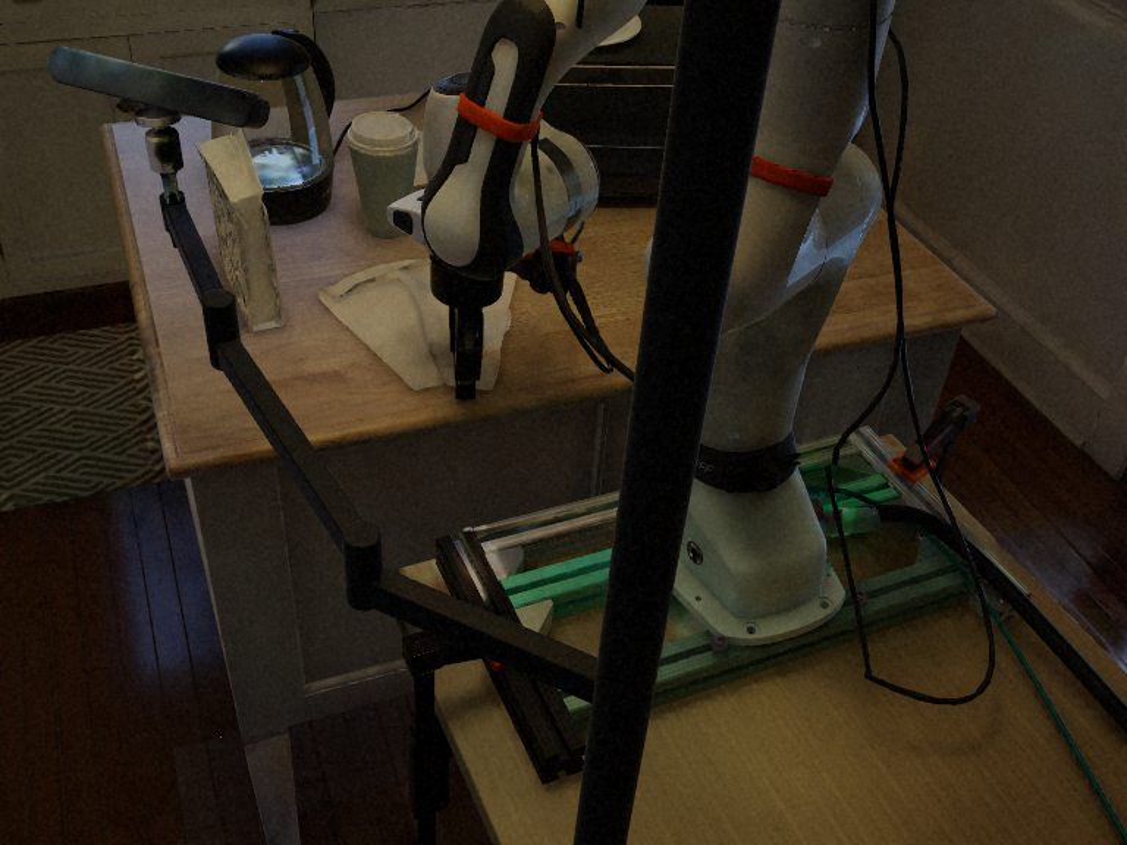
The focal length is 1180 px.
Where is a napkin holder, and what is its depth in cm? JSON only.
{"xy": [247, 207], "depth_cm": 128.9}
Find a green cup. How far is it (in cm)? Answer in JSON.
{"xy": [383, 189], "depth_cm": 149.6}
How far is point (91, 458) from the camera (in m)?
2.496
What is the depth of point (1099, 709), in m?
1.094
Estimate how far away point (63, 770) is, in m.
1.935
